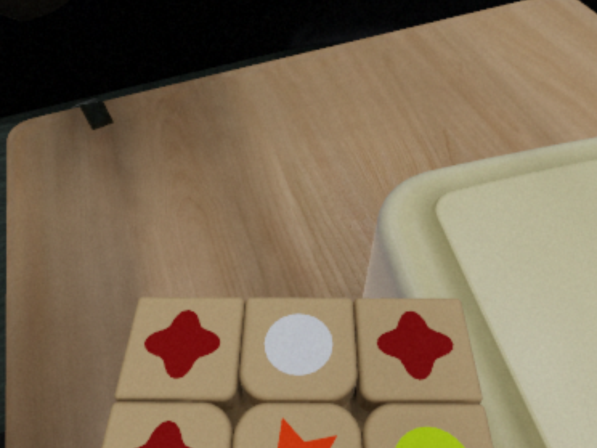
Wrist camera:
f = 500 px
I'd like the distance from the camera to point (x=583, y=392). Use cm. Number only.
14.0
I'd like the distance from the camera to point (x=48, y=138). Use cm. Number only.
45.0
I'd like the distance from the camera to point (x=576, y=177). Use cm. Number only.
19.1
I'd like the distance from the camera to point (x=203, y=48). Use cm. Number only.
153.6
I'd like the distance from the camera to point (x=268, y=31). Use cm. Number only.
156.6
